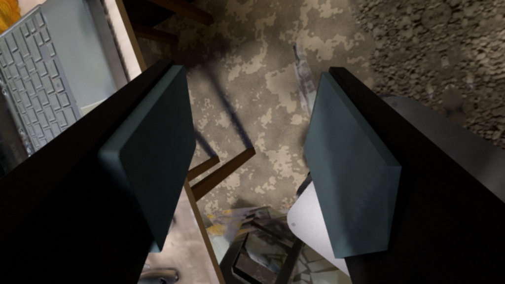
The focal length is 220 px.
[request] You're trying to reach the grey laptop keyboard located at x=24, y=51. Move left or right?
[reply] Left
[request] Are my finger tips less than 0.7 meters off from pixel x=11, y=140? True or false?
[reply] True
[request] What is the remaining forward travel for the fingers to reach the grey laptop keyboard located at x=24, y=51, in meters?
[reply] 0.190 meters
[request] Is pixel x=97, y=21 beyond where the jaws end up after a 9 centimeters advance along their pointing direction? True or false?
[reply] True
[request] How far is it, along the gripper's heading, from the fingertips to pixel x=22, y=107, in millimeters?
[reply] 176 millimeters
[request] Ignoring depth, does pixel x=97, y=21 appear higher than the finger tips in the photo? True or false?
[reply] True
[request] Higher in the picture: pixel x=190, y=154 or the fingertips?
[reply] The fingertips
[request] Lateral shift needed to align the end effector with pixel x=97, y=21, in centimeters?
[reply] Left: 14.4 centimeters
